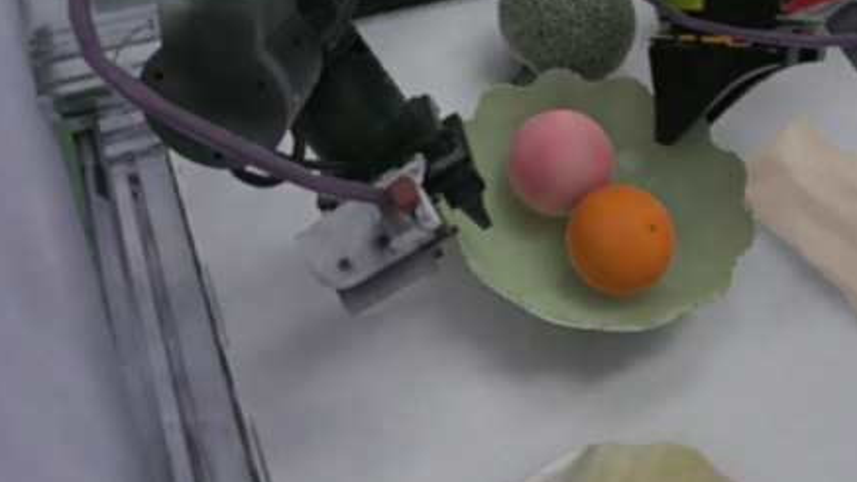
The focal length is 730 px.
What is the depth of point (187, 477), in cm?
43.4
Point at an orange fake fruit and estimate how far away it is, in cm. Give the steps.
Pixel: (612, 229)
Edge pixels: (582, 200), (660, 279)
Size in the image = sqrt((660 - 582)^2 + (279 - 200)^2) = 111 px
Actual size: about 7.5 cm
Depth = focal length * actual size / size in the image = 730 * 7.5 / 111 = 49.3 cm
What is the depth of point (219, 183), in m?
0.56
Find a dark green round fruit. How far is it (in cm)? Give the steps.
Pixel: (557, 16)
Edge pixels: (497, 19), (634, 12)
Size in the image = sqrt((634 - 497)^2 + (19 - 12)^2) = 137 px
Actual size: about 11.4 cm
Depth = focal length * actual size / size in the image = 730 * 11.4 / 137 = 60.7 cm
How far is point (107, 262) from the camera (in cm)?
55.5
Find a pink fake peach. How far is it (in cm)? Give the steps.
Pixel: (545, 176)
Edge pixels: (517, 194), (599, 126)
Size in the image = sqrt((599 - 517)^2 + (194 - 126)^2) = 107 px
Actual size: about 7.8 cm
Depth = focal length * actual size / size in the image = 730 * 7.8 / 107 = 53.2 cm
